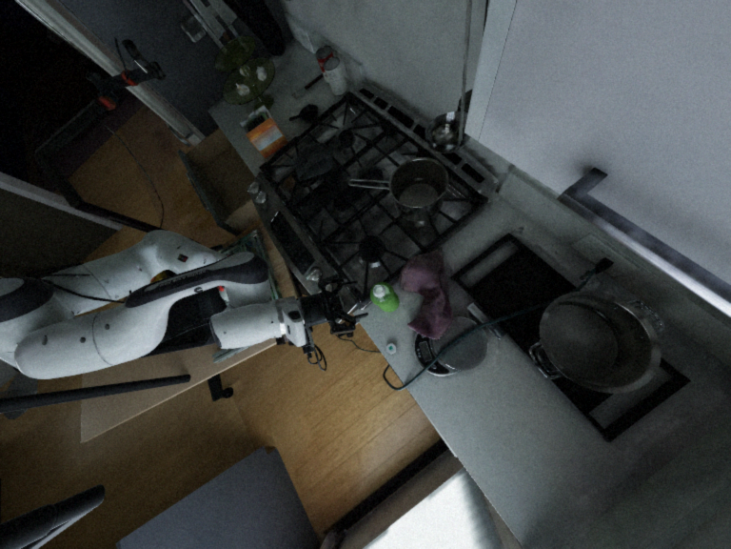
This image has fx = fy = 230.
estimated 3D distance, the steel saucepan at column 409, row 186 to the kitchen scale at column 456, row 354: 55.3 cm.
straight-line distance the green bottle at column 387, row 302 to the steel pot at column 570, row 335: 47.6 cm.
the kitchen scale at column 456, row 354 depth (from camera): 62.5 cm.
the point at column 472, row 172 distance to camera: 74.1 cm.
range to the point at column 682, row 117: 13.3 cm.
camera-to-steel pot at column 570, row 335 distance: 58.5 cm.
